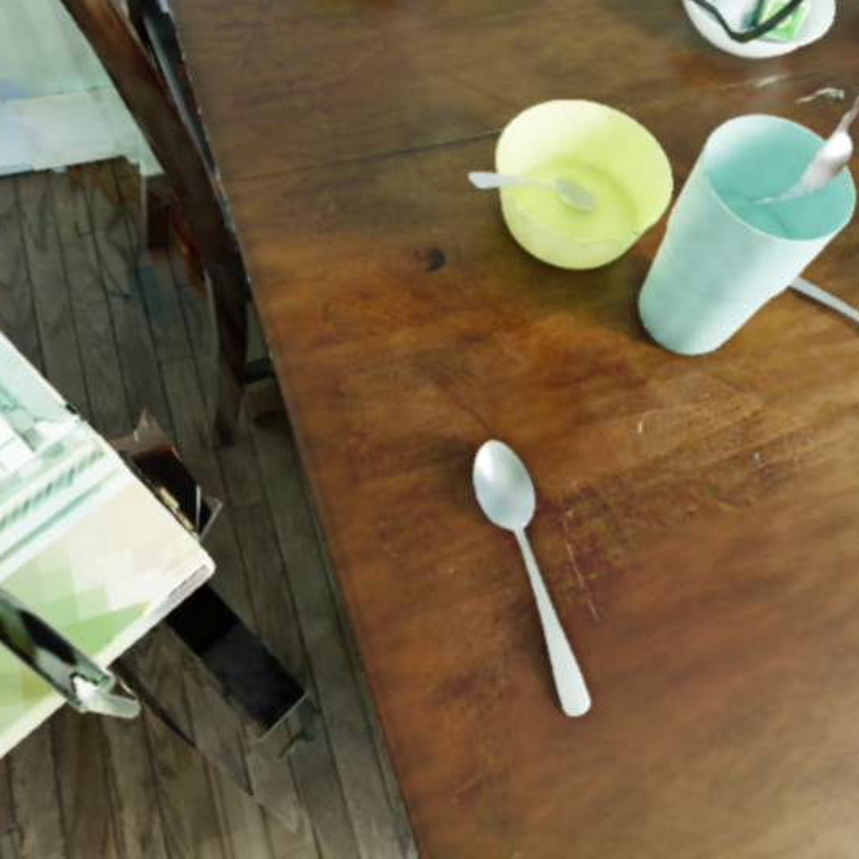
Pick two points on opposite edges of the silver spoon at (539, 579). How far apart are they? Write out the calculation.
True size ~ 15.7 cm
Edge pixels: (485, 443), (590, 704)
Size in the image = sqrt((590 - 485)**2 + (704 - 443)**2) = 281 px
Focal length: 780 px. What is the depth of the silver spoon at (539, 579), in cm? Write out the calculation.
Depth = focal length * true size / size in the image = 780 * 15.7 / 281 = 43.6 cm
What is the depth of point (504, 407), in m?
0.492
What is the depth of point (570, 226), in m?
0.557
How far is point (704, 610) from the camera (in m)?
0.455
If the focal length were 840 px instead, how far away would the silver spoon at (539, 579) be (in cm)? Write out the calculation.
Depth = focal length * true size / size in the image = 840 * 15.7 / 281 = 46.9 cm
